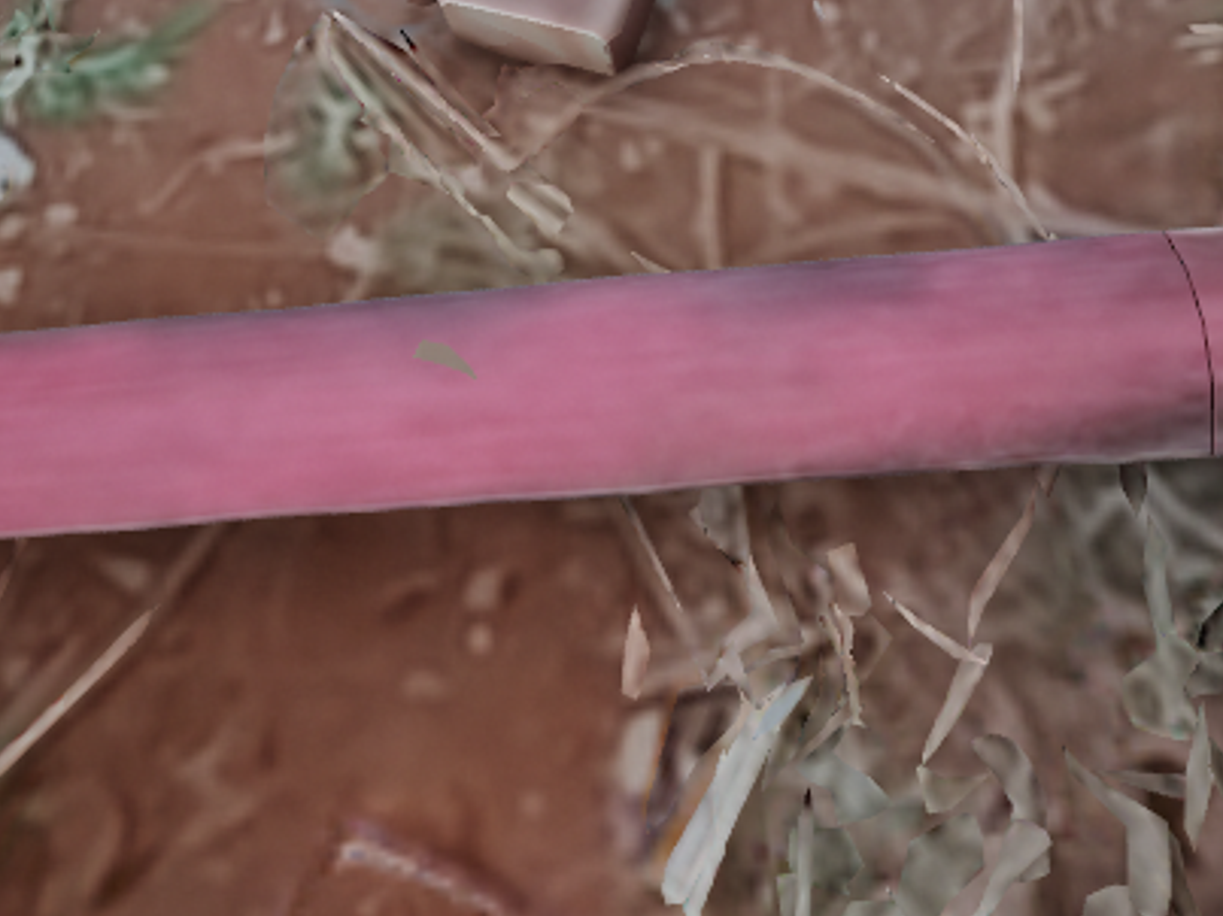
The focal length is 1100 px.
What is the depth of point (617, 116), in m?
0.26
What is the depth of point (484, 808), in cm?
22.4
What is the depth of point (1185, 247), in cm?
19.1
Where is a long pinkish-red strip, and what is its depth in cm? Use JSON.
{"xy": [802, 374], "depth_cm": 18.9}
